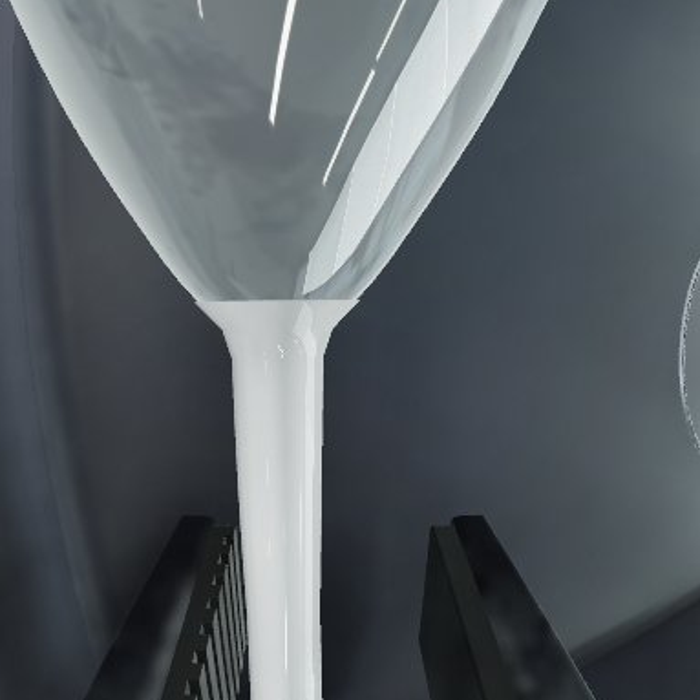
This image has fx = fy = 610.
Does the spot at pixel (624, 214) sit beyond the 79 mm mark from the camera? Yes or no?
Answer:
Yes.
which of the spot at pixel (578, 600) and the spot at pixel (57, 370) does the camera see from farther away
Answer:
The spot at pixel (578, 600).
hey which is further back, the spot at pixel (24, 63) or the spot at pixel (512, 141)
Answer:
The spot at pixel (512, 141).
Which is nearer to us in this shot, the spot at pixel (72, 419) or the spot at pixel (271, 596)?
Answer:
The spot at pixel (271, 596).
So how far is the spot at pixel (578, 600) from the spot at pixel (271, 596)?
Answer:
Around 102 mm.
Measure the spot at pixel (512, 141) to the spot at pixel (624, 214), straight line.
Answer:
Around 36 mm.
